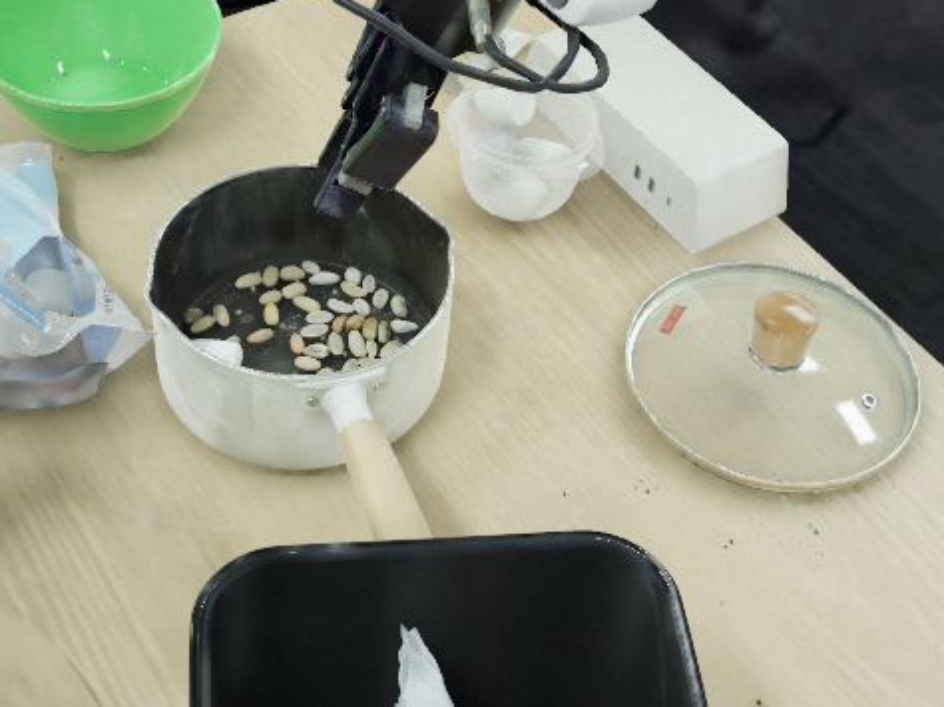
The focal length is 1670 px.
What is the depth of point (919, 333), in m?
2.032
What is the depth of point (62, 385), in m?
0.904
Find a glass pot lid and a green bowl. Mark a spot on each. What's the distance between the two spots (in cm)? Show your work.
Glass pot lid: at (799, 359), depth ≈ 92.7 cm
Green bowl: at (84, 56), depth ≈ 112.6 cm
Gap in the image plane ≈ 47.8 cm
Depth gap = 112.6 - 92.7 = 19.9 cm
Total distance = √(gap in the image plane² + depth gap²) = √(47.8² + 19.9²) = 51.8 cm
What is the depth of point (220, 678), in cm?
67.7
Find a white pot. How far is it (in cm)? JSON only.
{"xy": [228, 415], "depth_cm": 86.7}
